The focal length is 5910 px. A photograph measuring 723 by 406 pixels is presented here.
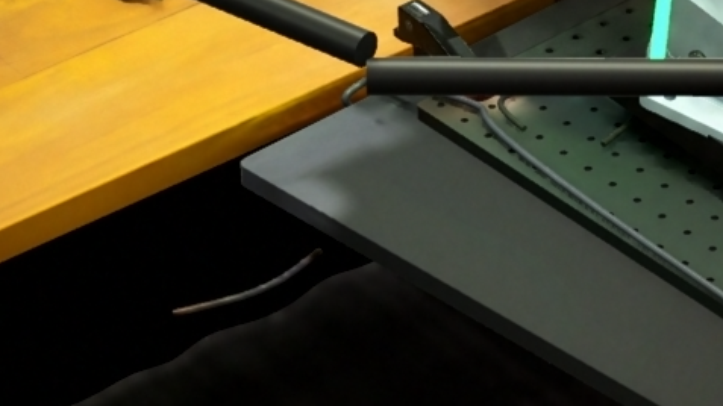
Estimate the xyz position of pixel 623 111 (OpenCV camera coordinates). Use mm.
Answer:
(184, -64, 4147)

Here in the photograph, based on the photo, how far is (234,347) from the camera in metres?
5.232

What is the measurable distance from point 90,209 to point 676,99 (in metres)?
0.421

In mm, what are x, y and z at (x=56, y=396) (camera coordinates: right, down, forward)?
(-265, 168, 5145)

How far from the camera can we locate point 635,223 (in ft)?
13.246

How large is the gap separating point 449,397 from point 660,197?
3.688 feet

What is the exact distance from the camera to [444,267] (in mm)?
4022

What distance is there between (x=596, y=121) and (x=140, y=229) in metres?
1.043

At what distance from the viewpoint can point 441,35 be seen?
418.4 cm

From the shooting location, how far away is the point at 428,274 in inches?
158.19

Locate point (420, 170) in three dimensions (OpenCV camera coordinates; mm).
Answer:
(41, -23, 4116)

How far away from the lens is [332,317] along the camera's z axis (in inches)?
207.27

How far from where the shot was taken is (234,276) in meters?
5.218

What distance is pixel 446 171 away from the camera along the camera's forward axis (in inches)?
161.95

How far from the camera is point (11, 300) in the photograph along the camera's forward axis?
505.4 centimetres
